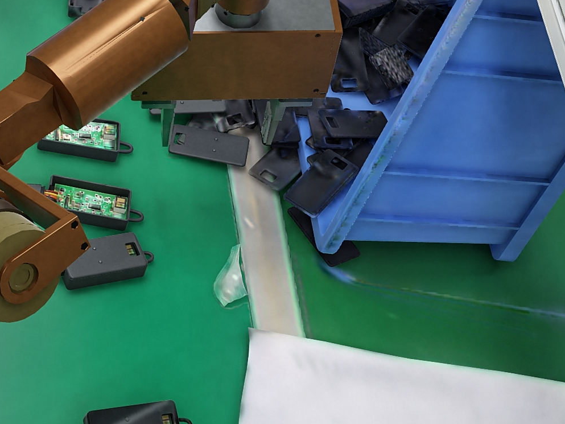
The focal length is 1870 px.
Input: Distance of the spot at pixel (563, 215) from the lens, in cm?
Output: Roughly 170 cm
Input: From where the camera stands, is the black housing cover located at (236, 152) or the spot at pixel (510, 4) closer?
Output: The spot at pixel (510, 4)
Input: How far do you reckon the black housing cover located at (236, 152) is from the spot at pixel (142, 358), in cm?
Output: Roughly 24 cm
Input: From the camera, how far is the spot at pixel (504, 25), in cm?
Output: Roughly 139 cm
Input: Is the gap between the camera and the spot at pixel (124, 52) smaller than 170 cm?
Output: Yes
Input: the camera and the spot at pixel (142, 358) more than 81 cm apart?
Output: Yes
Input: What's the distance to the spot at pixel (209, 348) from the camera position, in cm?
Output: Roughly 149 cm
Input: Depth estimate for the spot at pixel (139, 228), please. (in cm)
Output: Roughly 155 cm
